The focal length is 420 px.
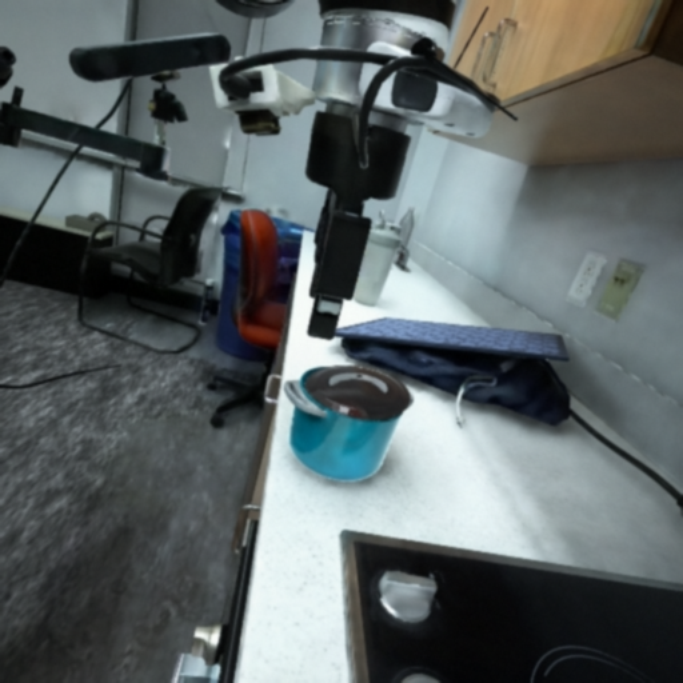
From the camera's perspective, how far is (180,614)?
3.725ft

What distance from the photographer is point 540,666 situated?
29.9 cm

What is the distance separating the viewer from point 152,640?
105.8cm

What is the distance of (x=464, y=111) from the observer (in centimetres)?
25.7

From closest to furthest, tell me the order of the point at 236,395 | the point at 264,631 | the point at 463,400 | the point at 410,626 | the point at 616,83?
1. the point at 264,631
2. the point at 410,626
3. the point at 616,83
4. the point at 463,400
5. the point at 236,395

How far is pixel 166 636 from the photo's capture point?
107.4cm

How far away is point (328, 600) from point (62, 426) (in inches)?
69.43

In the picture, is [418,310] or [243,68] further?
[418,310]

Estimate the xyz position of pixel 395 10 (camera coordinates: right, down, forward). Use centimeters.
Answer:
(3.3, -20.1, 25.7)

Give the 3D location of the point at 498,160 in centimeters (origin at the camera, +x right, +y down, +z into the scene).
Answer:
(58.4, -67.3, 157.6)

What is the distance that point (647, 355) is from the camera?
0.765m

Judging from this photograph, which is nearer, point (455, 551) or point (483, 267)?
point (455, 551)

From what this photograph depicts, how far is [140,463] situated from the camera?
63.21 inches

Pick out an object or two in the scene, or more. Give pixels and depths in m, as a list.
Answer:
- blue pot (343, 448): 0.408 m
- orange chair (267, 252): 2.024 m
- dark blue cloth (459, 378): 0.688 m
- blue checkered panel (383, 332): 0.789 m

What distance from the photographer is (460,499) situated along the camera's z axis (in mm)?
461

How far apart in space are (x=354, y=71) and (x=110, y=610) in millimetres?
1345

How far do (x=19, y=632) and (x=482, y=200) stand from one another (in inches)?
74.97

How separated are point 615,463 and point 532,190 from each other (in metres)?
0.922
